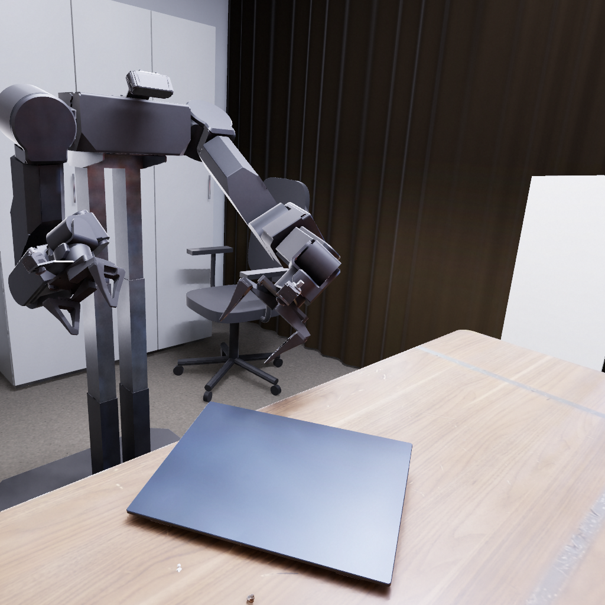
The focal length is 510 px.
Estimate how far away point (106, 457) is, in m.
1.411
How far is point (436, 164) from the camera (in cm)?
251.0
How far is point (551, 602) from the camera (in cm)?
50.6
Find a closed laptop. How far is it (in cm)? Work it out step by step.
Location: (230, 482)
Opposite edges: (166, 456), (401, 515)
Size in the image = √((401 - 166)² + (515 - 456)²) = 242 px
True size ≈ 29.7 cm
Depth = focal length · true size / size in the image = 510 · 29.7 / 242 = 62.6 cm
